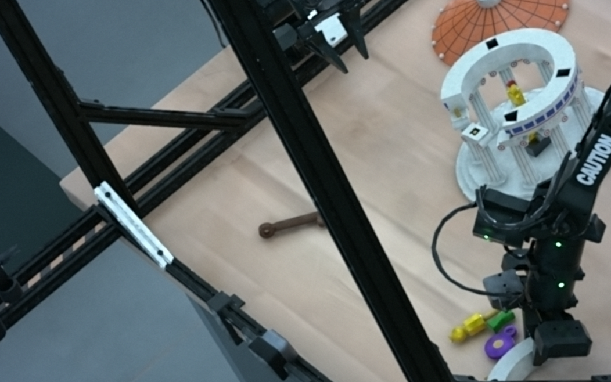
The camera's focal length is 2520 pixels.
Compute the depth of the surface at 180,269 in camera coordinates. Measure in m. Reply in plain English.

3.45 m, roughly.

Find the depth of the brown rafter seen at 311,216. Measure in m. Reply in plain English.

Roughly 3.42 m from the viewpoint.

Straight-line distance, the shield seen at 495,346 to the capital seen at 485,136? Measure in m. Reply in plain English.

Looks like 0.29 m.

